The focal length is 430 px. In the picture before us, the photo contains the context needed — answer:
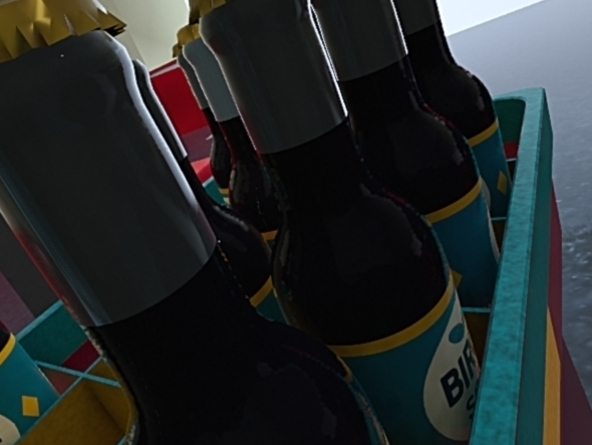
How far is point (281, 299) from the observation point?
124 mm

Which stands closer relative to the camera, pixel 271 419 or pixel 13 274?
pixel 271 419

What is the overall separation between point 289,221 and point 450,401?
6.8 centimetres

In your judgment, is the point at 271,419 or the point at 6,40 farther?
the point at 271,419

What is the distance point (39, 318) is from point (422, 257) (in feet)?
0.831

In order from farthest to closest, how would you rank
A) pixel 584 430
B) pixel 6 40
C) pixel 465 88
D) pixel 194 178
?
pixel 584 430 > pixel 465 88 > pixel 194 178 > pixel 6 40

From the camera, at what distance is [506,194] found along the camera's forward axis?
22.2cm

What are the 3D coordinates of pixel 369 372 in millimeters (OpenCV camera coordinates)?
(19, 39, 119)

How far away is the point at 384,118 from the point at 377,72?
1.6 centimetres

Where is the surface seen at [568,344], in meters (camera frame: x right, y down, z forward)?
(0.468, 0.208, 0.808)

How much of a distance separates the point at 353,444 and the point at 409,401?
54 mm

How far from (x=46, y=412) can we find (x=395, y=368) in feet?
0.585

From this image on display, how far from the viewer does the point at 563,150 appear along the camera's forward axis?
4.583ft

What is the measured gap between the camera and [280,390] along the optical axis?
0.237ft

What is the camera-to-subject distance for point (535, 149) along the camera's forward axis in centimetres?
21.7

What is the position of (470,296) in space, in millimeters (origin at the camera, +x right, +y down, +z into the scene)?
(66, 28, 175)

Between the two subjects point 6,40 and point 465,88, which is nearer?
point 6,40

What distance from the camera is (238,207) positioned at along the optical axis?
0.199 metres

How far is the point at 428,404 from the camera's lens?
0.125 meters

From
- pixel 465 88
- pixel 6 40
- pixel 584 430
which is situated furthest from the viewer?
pixel 584 430

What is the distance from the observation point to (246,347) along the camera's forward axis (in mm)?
71

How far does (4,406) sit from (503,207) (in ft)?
0.835

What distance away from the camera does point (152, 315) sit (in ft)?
0.197
